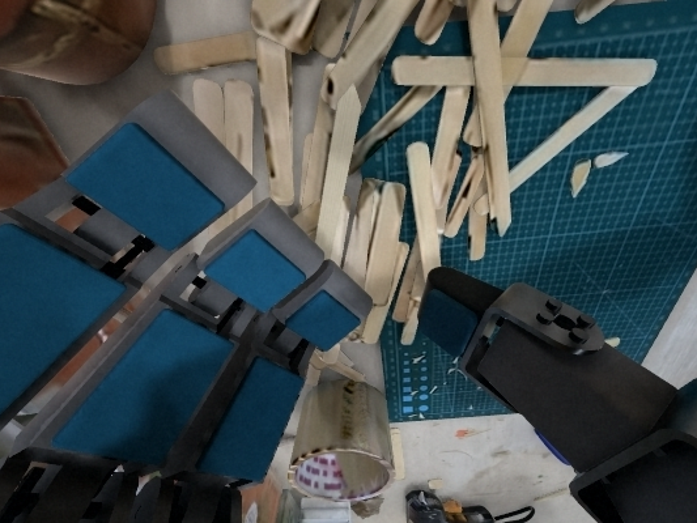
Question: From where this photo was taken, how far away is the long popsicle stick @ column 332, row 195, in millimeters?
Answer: Its depth is about 143 mm.

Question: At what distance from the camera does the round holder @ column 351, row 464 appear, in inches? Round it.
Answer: Approximately 9 in.

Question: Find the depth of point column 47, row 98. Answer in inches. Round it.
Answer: Roughly 5 in from the viewpoint.

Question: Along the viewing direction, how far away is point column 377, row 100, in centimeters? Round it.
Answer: 13 cm.

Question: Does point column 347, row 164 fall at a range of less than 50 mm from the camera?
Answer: No.

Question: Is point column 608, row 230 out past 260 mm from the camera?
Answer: No.

